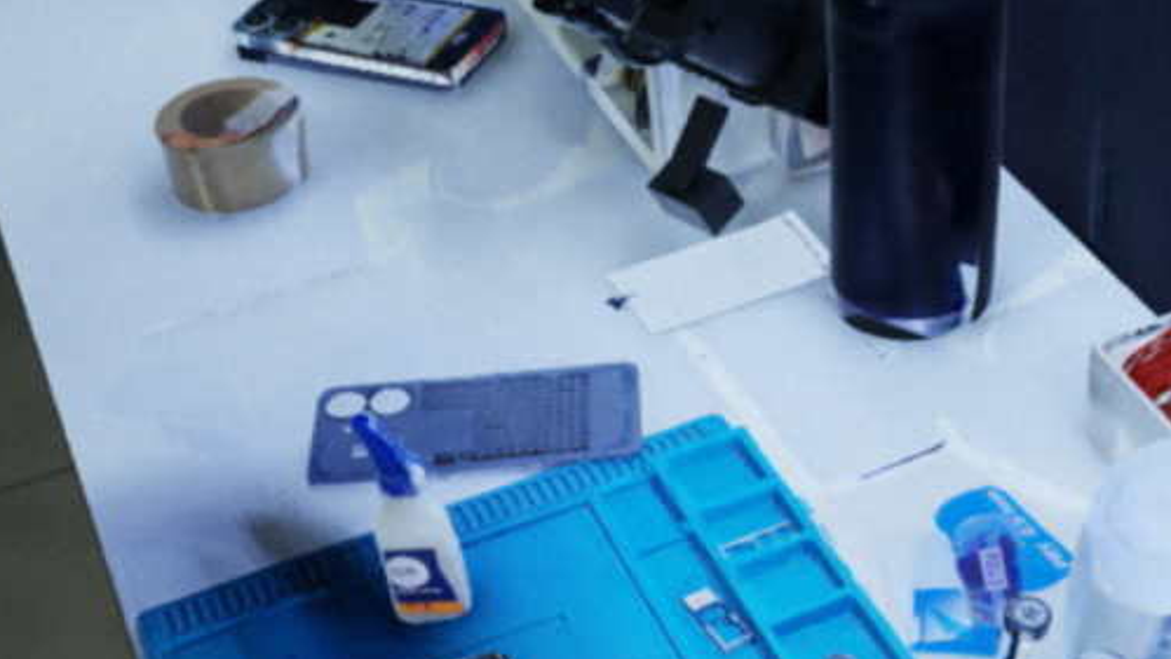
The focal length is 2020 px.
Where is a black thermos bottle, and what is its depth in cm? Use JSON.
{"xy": [881, 111], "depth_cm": 93.8}
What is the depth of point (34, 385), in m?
2.28
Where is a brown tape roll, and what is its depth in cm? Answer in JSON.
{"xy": [221, 132], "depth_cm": 120.4}
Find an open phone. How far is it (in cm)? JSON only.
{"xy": [407, 36], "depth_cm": 126.2}
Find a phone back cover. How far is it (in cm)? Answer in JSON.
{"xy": [463, 406], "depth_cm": 102.3}
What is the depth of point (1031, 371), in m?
1.01
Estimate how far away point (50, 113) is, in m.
1.27
